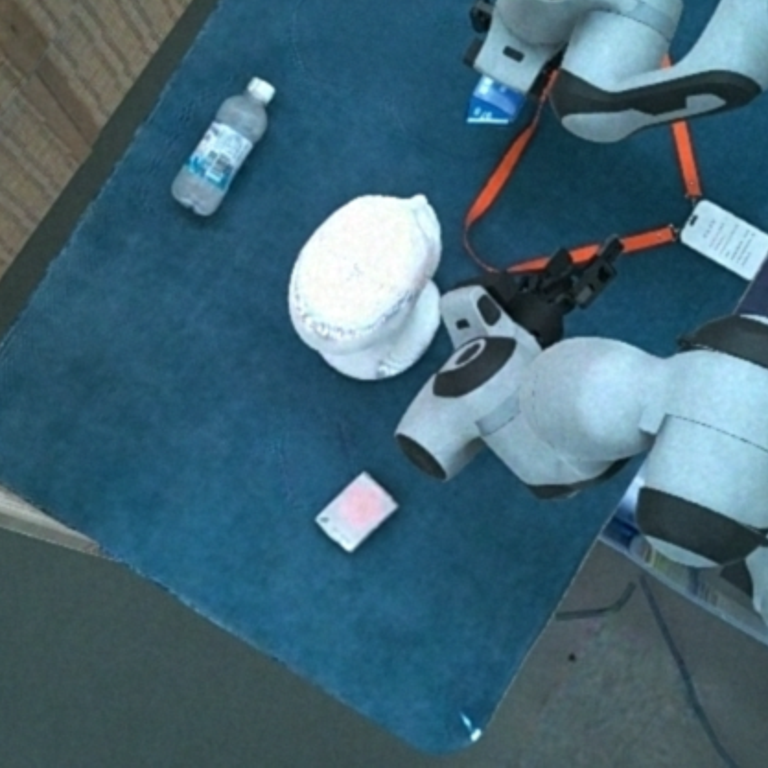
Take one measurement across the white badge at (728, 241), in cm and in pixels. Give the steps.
Real size ≈ 9.7 cm
Opposite edges: (688, 218), (762, 260)
Size in the image = √((762 − 688)² + (260 − 218)²) = 85 px
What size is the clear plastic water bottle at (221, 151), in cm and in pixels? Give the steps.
Real size ≈ 15.5 cm
Opposite edges: (186, 207), (257, 95)
Size in the image = √((257 − 186)² + (207 − 95)²) = 133 px
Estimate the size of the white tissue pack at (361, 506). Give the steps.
Real size ≈ 7.9 cm
Opposite edges: (331, 537), (380, 488)
Size in the image = √((380 − 331)² + (537 − 488)²) = 69 px
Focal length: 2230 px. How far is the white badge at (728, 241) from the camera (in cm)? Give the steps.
Depth = focal length × real size ÷ size in the image = 2230 × 9.7 ÷ 85 = 254.5 cm
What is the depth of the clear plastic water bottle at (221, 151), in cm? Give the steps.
Depth = focal length × real size ÷ size in the image = 2230 × 15.5 ÷ 133 = 259.9 cm
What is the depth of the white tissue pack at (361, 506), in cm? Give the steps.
Depth = focal length × real size ÷ size in the image = 2230 × 7.9 ÷ 69 = 255.3 cm
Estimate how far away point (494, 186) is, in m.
2.604
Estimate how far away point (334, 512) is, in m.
2.536
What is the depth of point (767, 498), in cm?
187.0
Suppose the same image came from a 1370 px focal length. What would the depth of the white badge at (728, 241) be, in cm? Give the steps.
Depth = focal length × real size ÷ size in the image = 1370 × 9.7 ÷ 85 = 156.3 cm
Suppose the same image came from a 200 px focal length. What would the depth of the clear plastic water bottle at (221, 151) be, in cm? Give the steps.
Depth = focal length × real size ÷ size in the image = 200 × 15.5 ÷ 133 = 23.3 cm
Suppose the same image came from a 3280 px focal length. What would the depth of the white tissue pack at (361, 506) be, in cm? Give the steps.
Depth = focal length × real size ÷ size in the image = 3280 × 7.9 ÷ 69 = 375.5 cm
